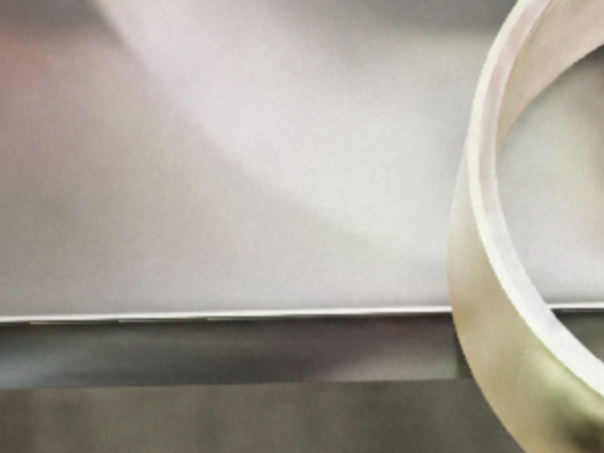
Work out how far the point at 574,317 is from the camera's viewpoint.
1. 1465 millimetres 2. 917 millimetres 3. 574 millimetres 4. 2340 millimetres
3.
The point at 65,298 — depth?
1. 341 millimetres 2. 575 millimetres 3. 202 millimetres
2.
Which is closer to where the photo was taken from, the point at 23,365 or the point at 117,435?
1. the point at 23,365 2. the point at 117,435
1.
Tell me how far into the scene the point at 69,158 sits, measured from the camera.
1. 345 millimetres 2. 1002 millimetres 3. 588 millimetres 4. 202 millimetres
3.
Could you estimate how far the point at 244,280 is from the camera?
1. 576 millimetres 2. 301 millimetres
1.
Distance from the point at 244,280 to the point at 395,200?
22 millimetres.
